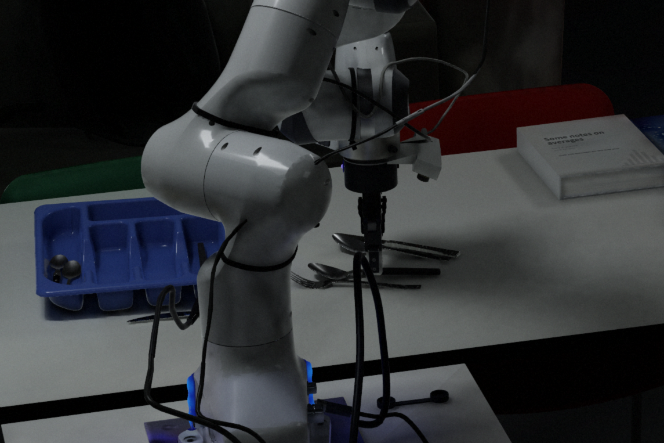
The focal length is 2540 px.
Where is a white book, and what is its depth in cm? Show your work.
Pixel: (597, 156)
Opposite edges: (529, 164), (657, 149)
Size in pixels = √((657 - 529)² + (164 - 149)²) = 129 px
True size ≈ 20.4 cm
Distance = focal length × true size / size in pixels = 2540 × 20.4 / 129 = 401.7 cm
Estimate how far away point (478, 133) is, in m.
4.321
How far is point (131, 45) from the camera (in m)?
5.167
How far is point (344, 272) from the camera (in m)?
3.659
